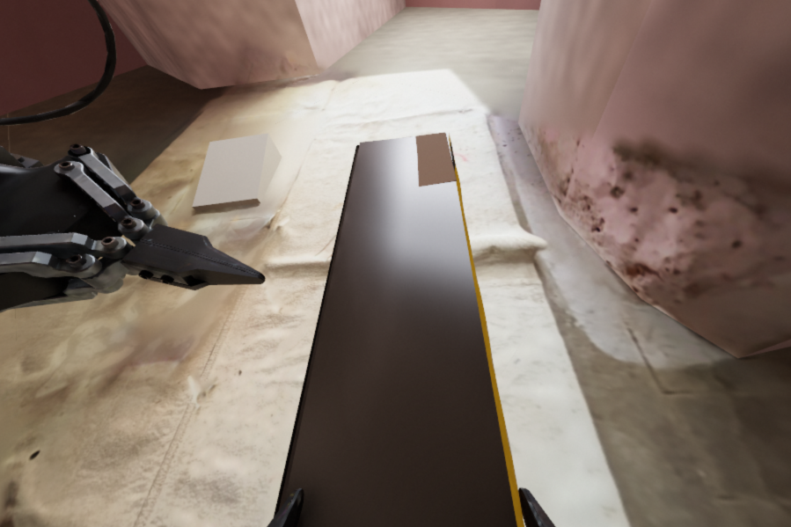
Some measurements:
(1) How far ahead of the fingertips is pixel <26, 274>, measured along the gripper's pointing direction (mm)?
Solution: Around 31 millimeters
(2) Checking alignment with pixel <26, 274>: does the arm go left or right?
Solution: Left
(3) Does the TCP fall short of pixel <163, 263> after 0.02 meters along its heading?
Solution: Yes
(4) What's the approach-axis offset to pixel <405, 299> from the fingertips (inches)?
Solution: Around 2.2 inches
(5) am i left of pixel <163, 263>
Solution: No
